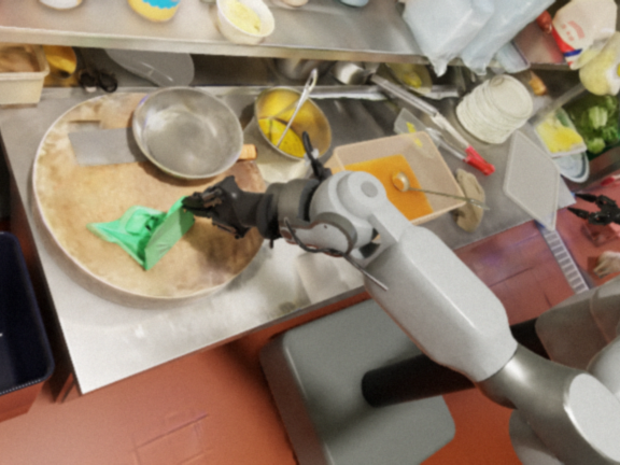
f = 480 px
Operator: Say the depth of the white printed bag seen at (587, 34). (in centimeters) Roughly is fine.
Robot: Approximately 154 centimetres
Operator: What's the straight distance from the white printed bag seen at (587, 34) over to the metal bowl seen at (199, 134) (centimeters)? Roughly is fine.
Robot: Approximately 134 centimetres
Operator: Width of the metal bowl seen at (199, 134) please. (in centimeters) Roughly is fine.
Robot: Approximately 20 centimetres
